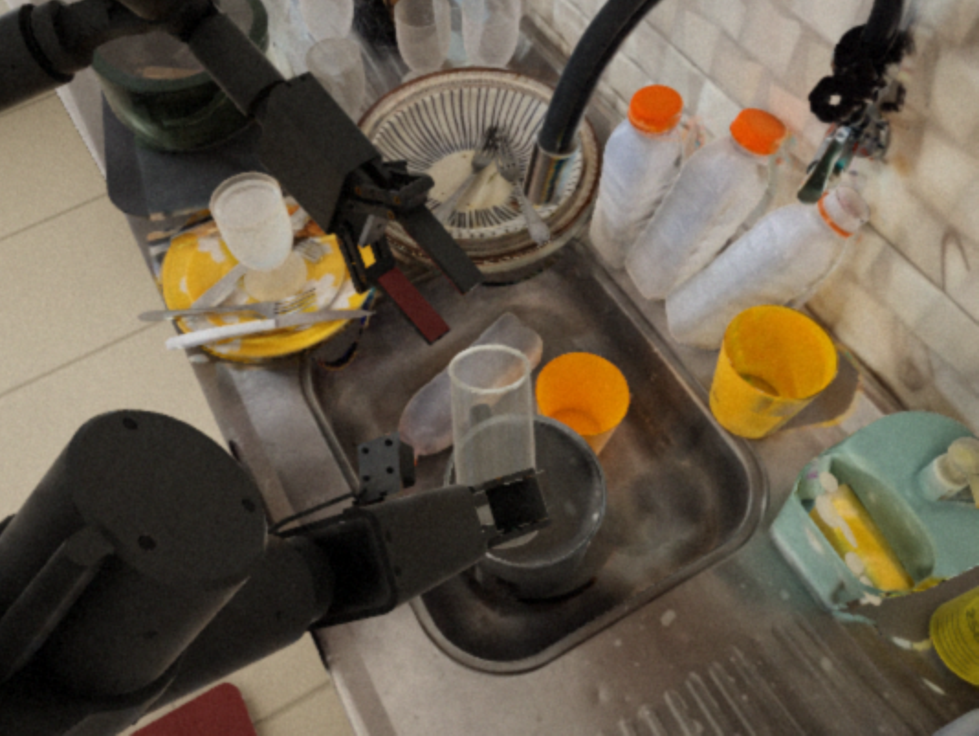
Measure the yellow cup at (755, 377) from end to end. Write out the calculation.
True span: about 12.7 cm
Endpoints: (715, 418), (813, 319)
Span in the image = sqrt((813 - 715)^2 + (418 - 319)^2) = 139 px
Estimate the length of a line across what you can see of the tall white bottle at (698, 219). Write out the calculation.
True span: about 7.1 cm
Endpoints: (666, 194), (725, 241)
Span in the image = sqrt((725 - 666)^2 + (241 - 194)^2) = 75 px
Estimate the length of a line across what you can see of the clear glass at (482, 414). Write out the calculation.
True span: about 5.5 cm
Endpoints: (453, 416), (533, 412)
Span in the image = sqrt((533 - 453)^2 + (416 - 412)^2) = 80 px
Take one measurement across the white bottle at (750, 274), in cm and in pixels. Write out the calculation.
True span: about 20.4 cm
Endpoints: (669, 327), (866, 202)
Span in the image = sqrt((866 - 669)^2 + (327 - 202)^2) = 233 px
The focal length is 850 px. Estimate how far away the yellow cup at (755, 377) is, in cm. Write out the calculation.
Distance = focal length * true span / span in the image = 850 * 12.7 / 139 = 77.7 cm
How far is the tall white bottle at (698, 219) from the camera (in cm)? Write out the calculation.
Distance = focal length * true span / span in the image = 850 * 7.1 / 75 = 80.5 cm
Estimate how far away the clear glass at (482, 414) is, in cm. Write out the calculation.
Distance = focal length * true span / span in the image = 850 * 5.5 / 80 = 58.4 cm
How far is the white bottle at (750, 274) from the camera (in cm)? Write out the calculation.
Distance = focal length * true span / span in the image = 850 * 20.4 / 233 = 74.4 cm
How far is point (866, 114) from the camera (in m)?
0.631
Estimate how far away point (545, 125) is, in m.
0.471
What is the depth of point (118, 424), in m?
0.228
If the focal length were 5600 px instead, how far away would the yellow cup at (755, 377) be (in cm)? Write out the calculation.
Distance = focal length * true span / span in the image = 5600 * 12.7 / 139 = 511.7 cm
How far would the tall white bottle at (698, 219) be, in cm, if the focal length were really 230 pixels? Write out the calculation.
Distance = focal length * true span / span in the image = 230 * 7.1 / 75 = 21.8 cm
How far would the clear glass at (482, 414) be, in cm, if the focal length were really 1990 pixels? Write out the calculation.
Distance = focal length * true span / span in the image = 1990 * 5.5 / 80 = 136.8 cm
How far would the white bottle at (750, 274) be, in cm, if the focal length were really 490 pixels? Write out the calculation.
Distance = focal length * true span / span in the image = 490 * 20.4 / 233 = 42.9 cm
